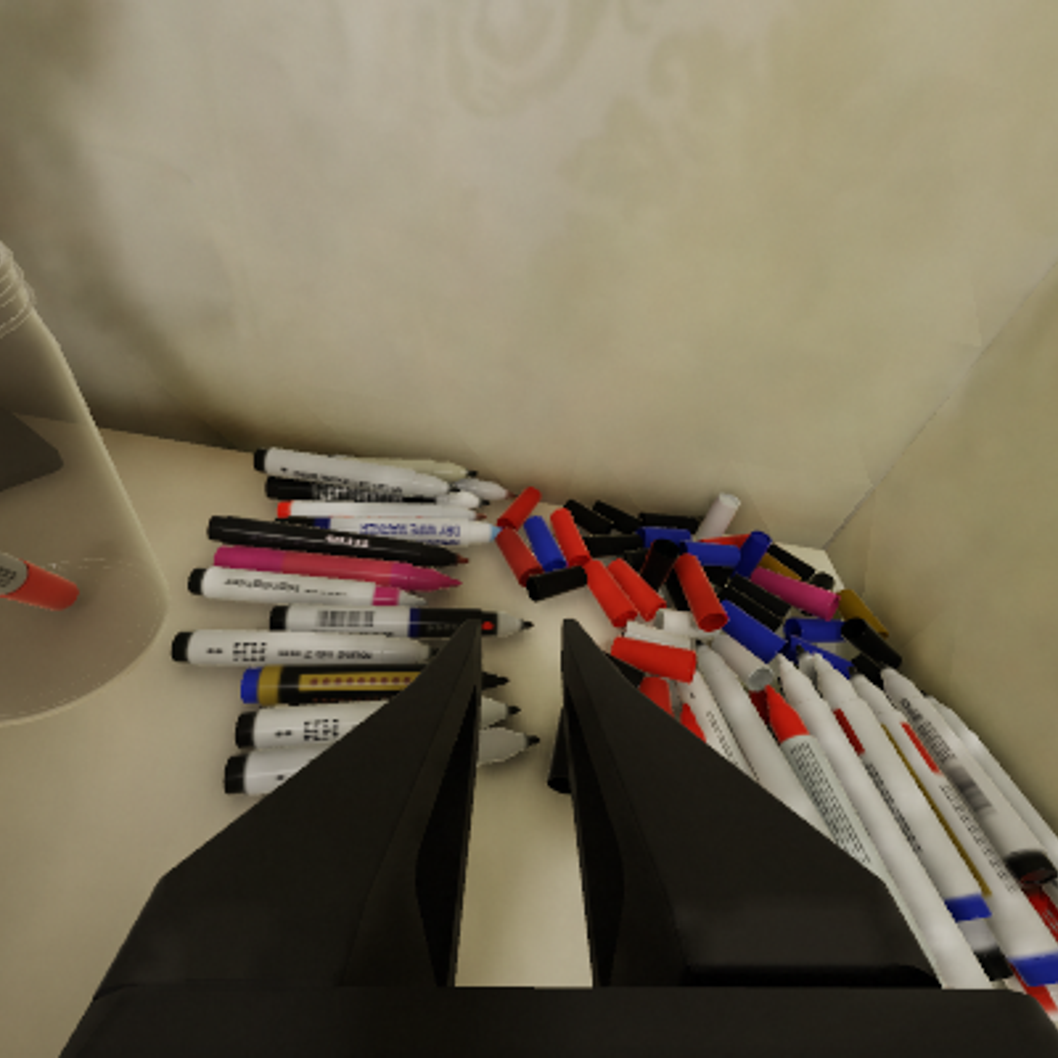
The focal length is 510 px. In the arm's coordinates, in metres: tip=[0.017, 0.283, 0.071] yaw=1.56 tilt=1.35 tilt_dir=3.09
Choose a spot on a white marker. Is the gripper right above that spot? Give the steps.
White marker: at (916, 815)
Spot straight below the gripper: (465, 838)
Offset right in the image ≈ 0.187 m
Offset up in the image ≈ 0.008 m
Image right, in the arm's axes = (cos(yaw), sin(yaw)) = (cos(1.56), sin(1.56)) = (0.011, 1.000)
Image up, in the arm's axes = (-sin(yaw), cos(yaw)) = (-1.000, 0.011)
Move = offset right * image right + offset up * image up = 0.187 * (0.011, 1.000) + 0.008 * (-1.000, 0.011) = (-0.006, 0.187) m
New position = tip + move = (0.017, 0.283) + (-0.006, 0.187) = (0.011, 0.470) m
Distance to move = sqrt((-0.006)^2 + 0.187^2) = 0.187 m
Lined up (within 0.02 m)? 0.187 >= 0.02, so no
